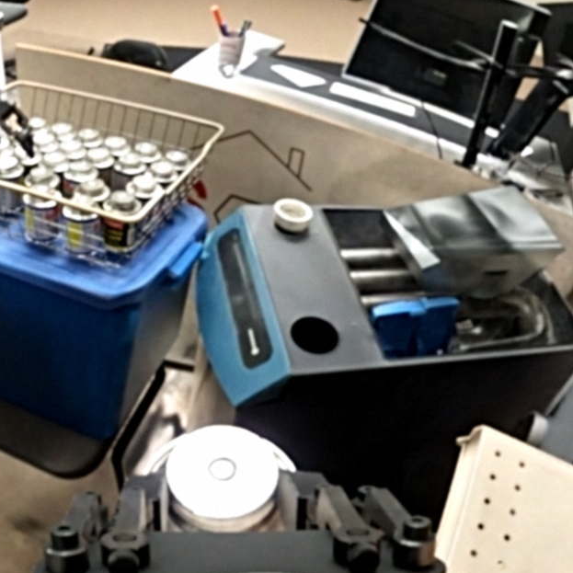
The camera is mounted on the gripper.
The camera sees the grey angular cover at column 491, row 235 at a depth of 44.8 in.
Relative to the camera, the wire basket at column 163, row 193 sits at a depth of 36.8 in.
The distance between the camera and the chair at column 68, row 456 comes out to 44.0 in.
